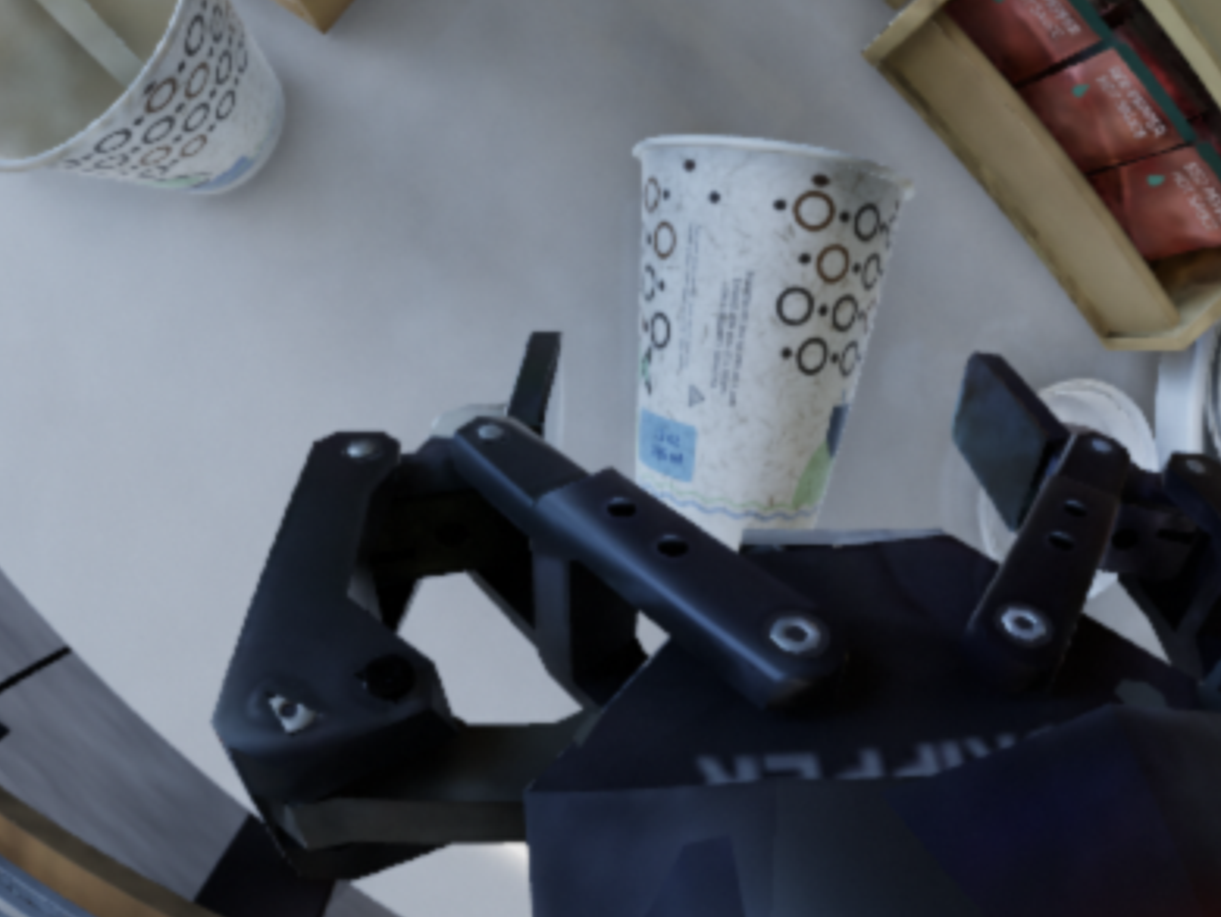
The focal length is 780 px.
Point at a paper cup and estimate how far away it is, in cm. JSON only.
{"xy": [734, 276], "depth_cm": 20.2}
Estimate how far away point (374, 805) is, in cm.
6.5
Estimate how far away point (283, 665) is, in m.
0.068
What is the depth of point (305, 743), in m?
0.061
